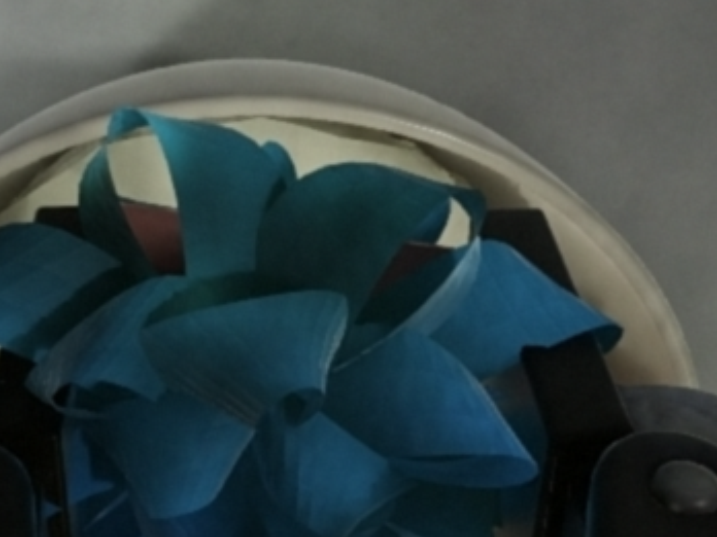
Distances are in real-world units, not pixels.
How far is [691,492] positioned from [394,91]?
10.9cm

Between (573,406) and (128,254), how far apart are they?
3.7 centimetres

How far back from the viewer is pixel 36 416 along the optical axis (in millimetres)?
91

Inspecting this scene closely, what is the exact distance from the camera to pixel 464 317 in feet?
0.346

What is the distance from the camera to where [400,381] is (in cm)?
9.7

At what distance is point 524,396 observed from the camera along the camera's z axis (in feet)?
0.337

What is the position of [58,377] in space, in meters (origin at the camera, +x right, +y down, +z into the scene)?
(-0.021, 0.008, 0.084)

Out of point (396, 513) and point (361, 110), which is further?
point (361, 110)

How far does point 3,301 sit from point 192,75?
9.3 cm

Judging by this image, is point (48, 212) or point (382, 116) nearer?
point (48, 212)

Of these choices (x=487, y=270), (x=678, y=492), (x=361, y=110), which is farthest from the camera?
(x=361, y=110)

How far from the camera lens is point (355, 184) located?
0.314 feet

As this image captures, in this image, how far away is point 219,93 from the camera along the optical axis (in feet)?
0.548

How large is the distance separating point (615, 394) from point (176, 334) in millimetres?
36

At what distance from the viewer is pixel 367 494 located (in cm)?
9.5

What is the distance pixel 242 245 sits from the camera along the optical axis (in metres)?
0.099

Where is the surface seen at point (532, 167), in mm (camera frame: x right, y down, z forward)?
(25, -15, 178)

